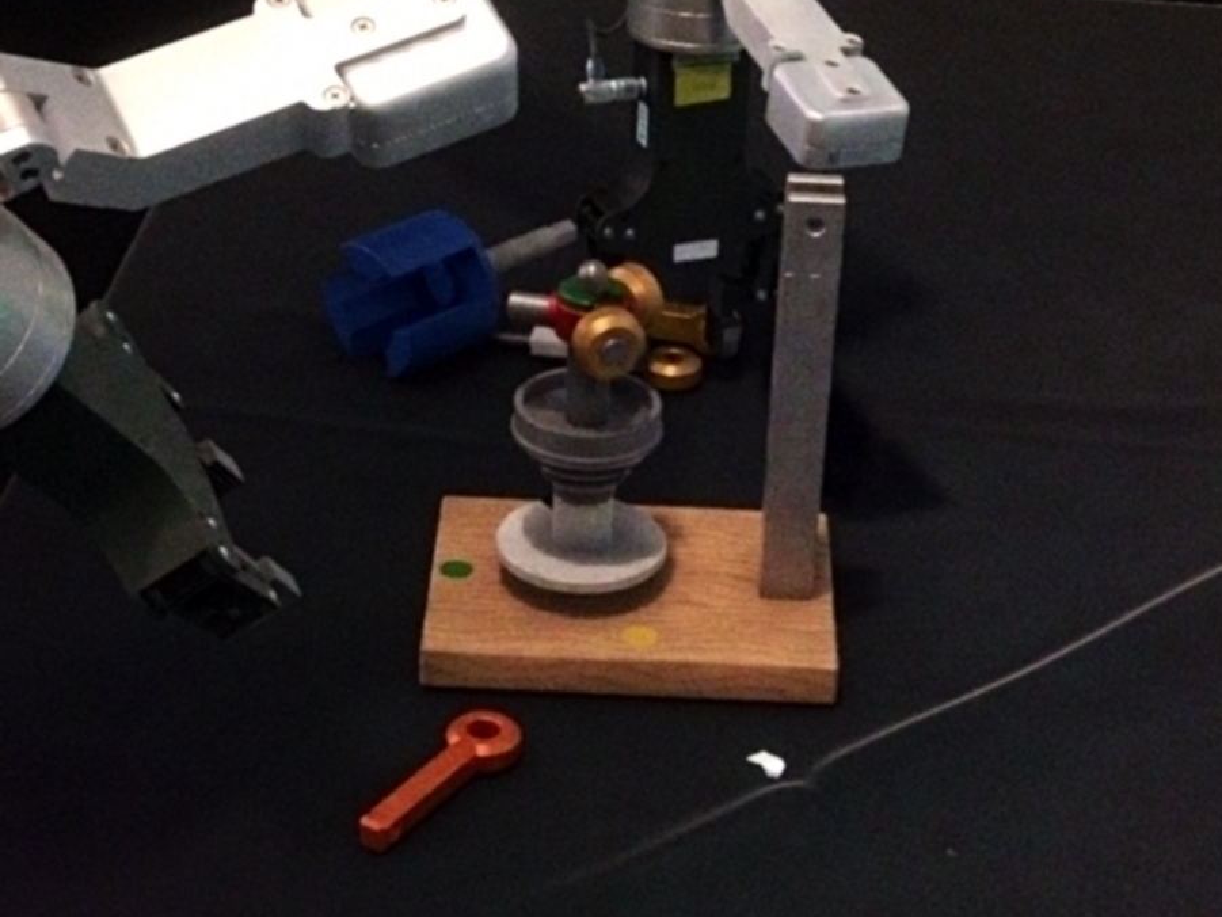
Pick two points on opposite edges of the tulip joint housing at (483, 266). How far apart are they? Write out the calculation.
True span ≈ 12.2 cm
Endpoints: (333, 324), (576, 231)
Span in the image = sqrt((576 - 333)^2 + (324 - 231)^2) = 260 px
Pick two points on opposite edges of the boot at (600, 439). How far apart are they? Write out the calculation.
True span ≈ 5.4 cm
Endpoints: (511, 430), (657, 445)
Span in the image = sqrt((657 - 511)^2 + (445 - 430)^2) = 147 px
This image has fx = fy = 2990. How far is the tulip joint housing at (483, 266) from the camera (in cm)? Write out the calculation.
Depth = focal length * true span / span in the image = 2990 * 12.2 / 260 = 140.3 cm
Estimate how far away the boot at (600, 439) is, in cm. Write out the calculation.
Depth = focal length * true span / span in the image = 2990 * 5.4 / 147 = 109.8 cm
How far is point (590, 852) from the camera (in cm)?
101.2
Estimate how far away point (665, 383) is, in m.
1.299
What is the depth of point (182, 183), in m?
0.679
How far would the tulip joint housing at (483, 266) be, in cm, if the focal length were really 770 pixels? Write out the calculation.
Depth = focal length * true span / span in the image = 770 * 12.2 / 260 = 36.1 cm
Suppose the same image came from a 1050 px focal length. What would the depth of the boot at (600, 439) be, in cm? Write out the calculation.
Depth = focal length * true span / span in the image = 1050 * 5.4 / 147 = 38.6 cm
